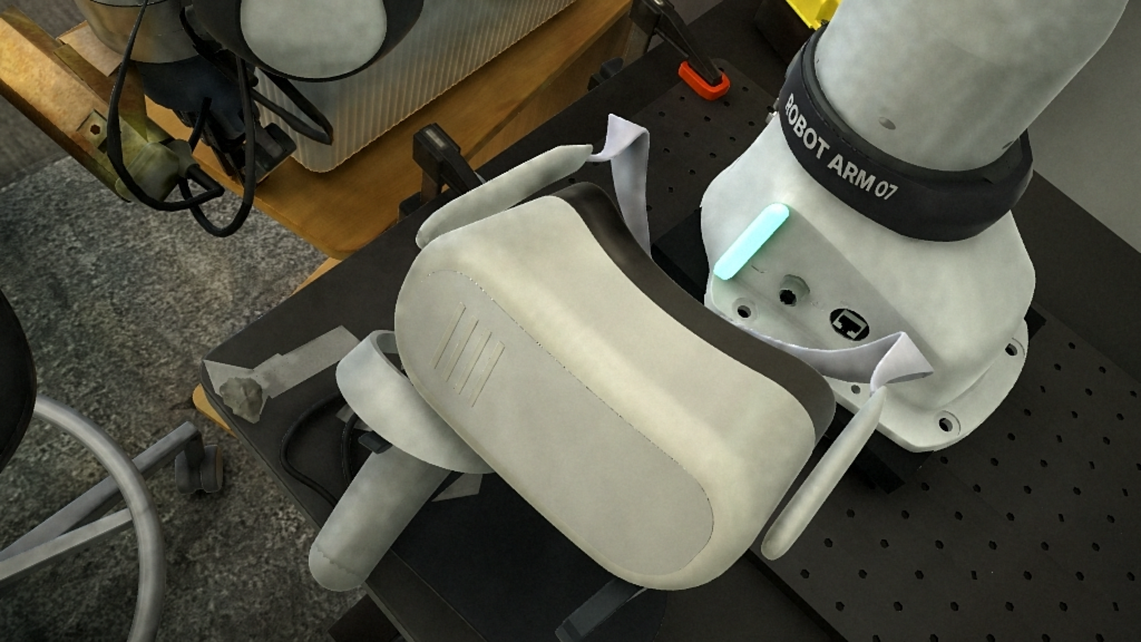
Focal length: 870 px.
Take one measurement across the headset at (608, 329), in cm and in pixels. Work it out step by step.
True span ≈ 18.3 cm
Edges: (451, 201), (821, 504)
Apparent span = √((821 - 451)² + (504 - 201)²) = 478 px
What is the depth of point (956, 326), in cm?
46.4
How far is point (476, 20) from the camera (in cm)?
70.4
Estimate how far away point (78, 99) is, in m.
0.472
